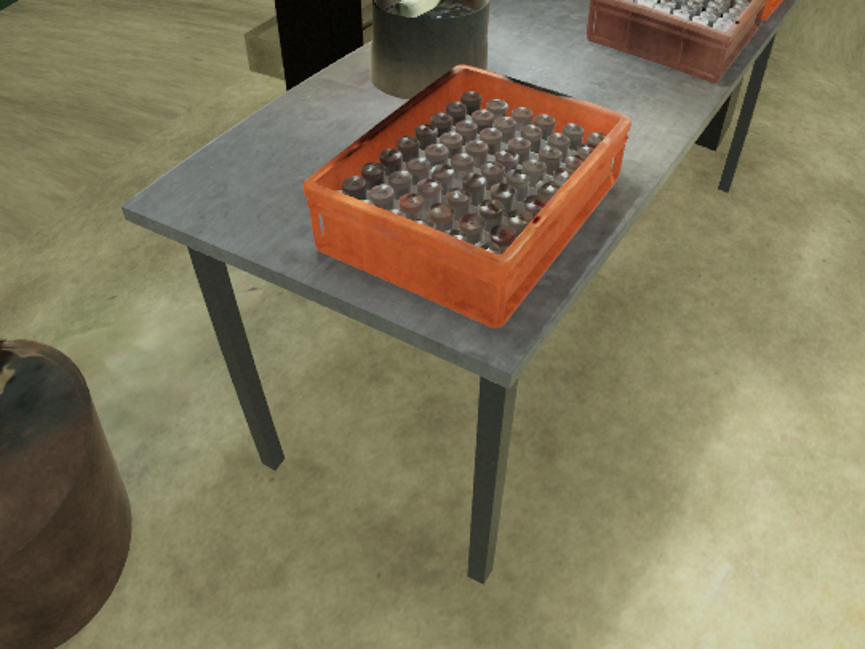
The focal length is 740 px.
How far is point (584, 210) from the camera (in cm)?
105.8
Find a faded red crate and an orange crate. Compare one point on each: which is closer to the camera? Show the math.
Faded red crate: at (625, 35), depth ≈ 138.6 cm
Orange crate: at (448, 261), depth ≈ 88.0 cm
Compare the depths: 88.0 < 138.6
Answer: orange crate
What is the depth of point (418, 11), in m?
1.206
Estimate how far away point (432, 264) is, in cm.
92.0
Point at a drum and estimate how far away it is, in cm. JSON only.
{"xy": [0, 446], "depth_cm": 135.1}
